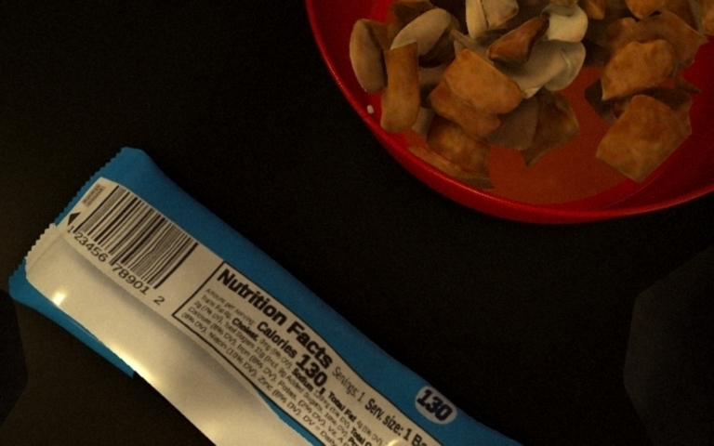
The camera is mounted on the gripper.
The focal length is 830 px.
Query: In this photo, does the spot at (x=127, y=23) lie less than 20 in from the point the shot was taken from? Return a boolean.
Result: True
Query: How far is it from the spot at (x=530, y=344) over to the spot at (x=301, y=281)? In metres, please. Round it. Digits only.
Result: 0.06
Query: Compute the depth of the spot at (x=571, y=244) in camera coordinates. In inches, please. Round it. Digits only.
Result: 8
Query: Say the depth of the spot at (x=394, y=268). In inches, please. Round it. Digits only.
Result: 8
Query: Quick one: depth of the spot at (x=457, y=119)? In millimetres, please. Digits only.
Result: 206
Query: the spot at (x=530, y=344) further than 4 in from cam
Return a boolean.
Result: True
